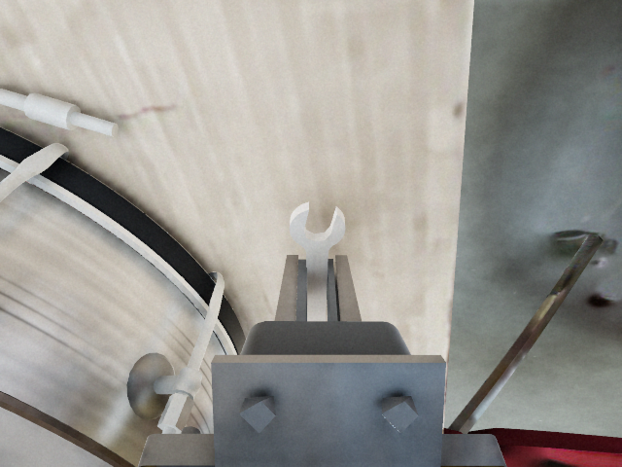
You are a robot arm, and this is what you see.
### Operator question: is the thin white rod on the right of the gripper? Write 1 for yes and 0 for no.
0

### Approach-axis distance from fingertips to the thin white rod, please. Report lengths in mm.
around 28 mm

